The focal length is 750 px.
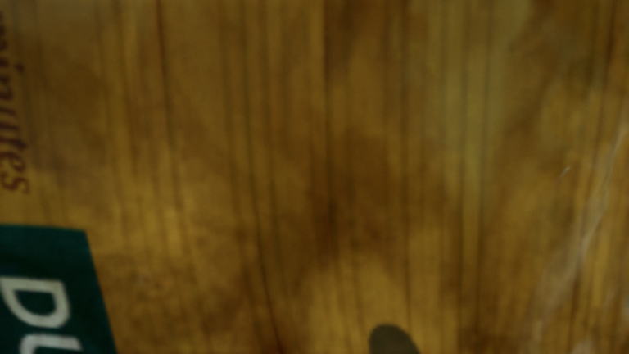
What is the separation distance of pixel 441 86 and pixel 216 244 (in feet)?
0.081

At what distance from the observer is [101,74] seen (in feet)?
0.210

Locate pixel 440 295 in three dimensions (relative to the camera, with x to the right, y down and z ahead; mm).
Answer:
(12, 11, 71)

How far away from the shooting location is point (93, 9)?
0.205 ft

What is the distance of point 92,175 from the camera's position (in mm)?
67

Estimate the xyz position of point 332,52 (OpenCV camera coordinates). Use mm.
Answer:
(2, -11, 64)

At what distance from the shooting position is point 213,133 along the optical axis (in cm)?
6.7

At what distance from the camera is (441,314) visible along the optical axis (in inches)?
2.81

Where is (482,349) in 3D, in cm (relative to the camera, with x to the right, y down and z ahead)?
(1.6, 1.6, 7.2)

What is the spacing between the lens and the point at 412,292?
0.233 ft

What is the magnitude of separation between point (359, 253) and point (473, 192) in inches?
0.47

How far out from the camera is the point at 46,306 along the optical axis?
0.072 meters

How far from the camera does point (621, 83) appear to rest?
67 millimetres

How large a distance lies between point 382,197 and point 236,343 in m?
0.020

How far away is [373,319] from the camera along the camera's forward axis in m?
0.072
